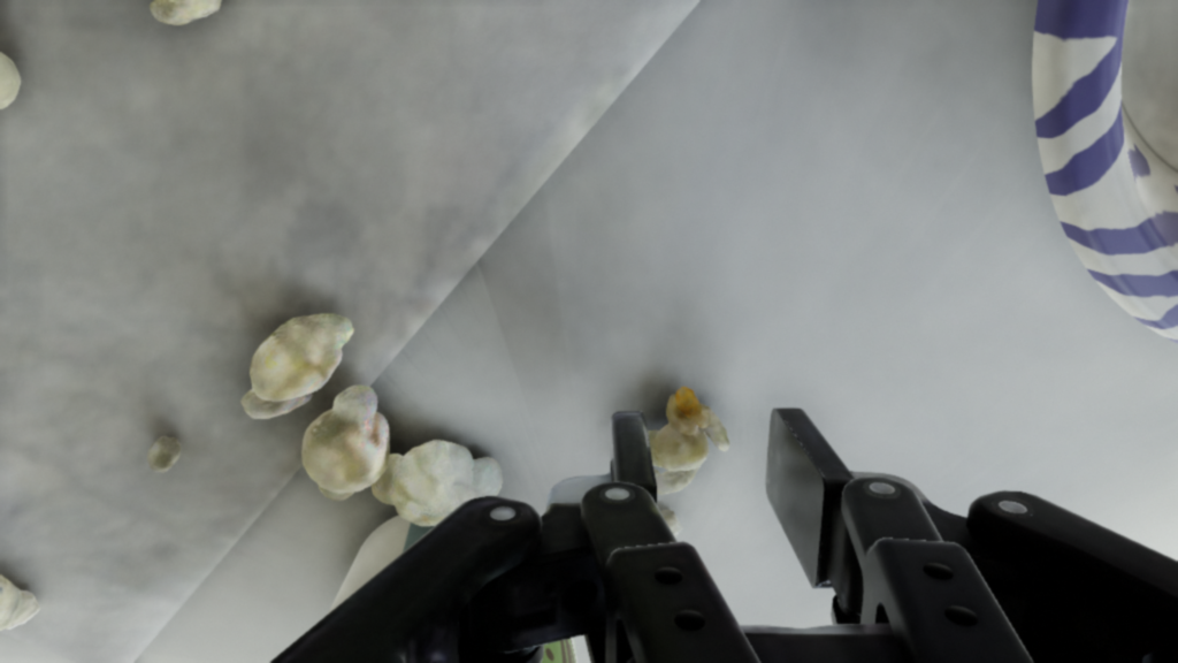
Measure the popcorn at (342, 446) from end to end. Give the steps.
Actual size ≈ 2.1 cm
Edge pixels: (306, 471), (385, 419)
Apparent size = √((385 − 306)² + (471 − 419)²) = 95 px
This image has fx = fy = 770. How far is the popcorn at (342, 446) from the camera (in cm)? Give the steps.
Depth = focal length × actual size / apparent size = 770 × 2.1 / 95 = 17.0 cm
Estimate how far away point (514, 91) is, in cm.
14.7
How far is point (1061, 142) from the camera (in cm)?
12.0
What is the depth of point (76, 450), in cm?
18.7
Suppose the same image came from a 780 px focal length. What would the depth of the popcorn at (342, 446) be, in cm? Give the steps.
Depth = focal length × actual size / apparent size = 780 × 2.1 / 95 = 17.2 cm
